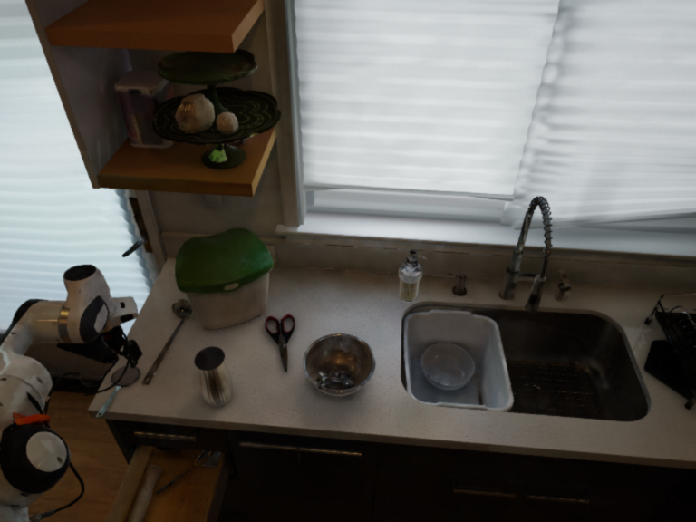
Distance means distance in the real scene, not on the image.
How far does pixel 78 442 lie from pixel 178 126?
68.63 inches

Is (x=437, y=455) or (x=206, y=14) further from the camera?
(x=437, y=455)

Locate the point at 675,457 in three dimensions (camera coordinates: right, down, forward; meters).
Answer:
(0.815, 0.488, 1.337)

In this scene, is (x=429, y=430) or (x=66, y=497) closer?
(x=429, y=430)

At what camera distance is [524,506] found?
1593 millimetres

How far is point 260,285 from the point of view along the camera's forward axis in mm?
1579

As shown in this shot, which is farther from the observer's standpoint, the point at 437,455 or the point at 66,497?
the point at 66,497

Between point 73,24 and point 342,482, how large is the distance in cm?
136.3

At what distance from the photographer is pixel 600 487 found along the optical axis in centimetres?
148.2

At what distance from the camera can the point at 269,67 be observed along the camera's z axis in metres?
1.434

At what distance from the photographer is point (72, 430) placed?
94.53 inches

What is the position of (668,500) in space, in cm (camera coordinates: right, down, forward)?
(89.3, 66.8, 149.7)

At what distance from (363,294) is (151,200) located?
29.96 inches

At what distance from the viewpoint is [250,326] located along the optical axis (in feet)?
5.435

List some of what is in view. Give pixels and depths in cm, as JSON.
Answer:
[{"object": "bowl", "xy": [443, 363], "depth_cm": 180.6}, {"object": "dish rack", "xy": [666, 356], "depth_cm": 156.5}, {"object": "tall silver steel cup", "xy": [220, 375], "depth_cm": 137.3}]

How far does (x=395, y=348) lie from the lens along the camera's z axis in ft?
5.232

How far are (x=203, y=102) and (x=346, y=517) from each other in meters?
1.342

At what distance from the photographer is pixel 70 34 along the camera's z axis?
110.1cm
